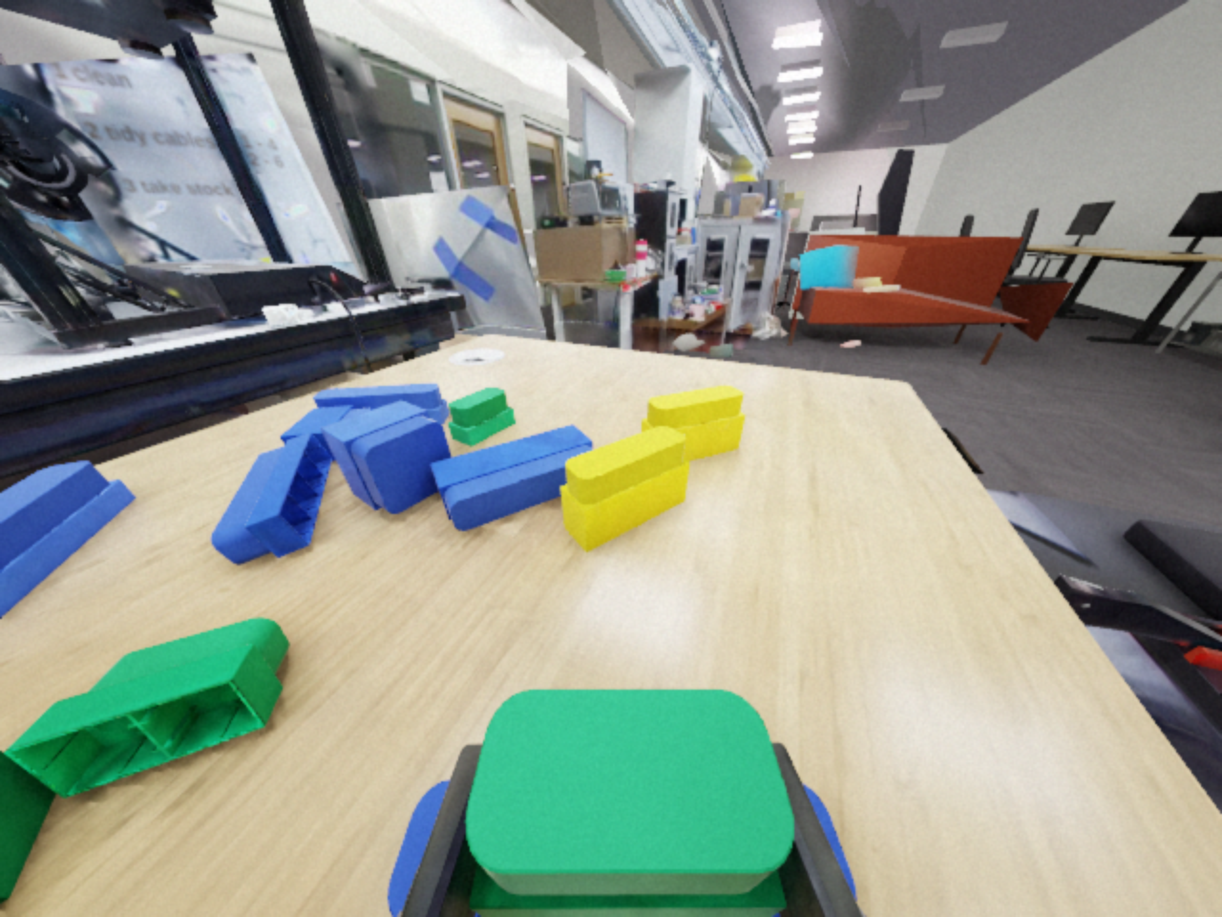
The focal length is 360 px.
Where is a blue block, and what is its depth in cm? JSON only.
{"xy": [396, 480], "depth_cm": 26.5}
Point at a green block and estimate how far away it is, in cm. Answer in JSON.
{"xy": [167, 690], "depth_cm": 14.0}
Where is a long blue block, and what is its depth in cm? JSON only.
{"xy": [275, 484], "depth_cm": 25.7}
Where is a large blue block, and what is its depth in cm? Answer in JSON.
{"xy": [482, 486], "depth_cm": 25.8}
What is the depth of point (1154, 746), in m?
0.150
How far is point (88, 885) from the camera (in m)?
0.120
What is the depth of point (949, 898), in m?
0.116
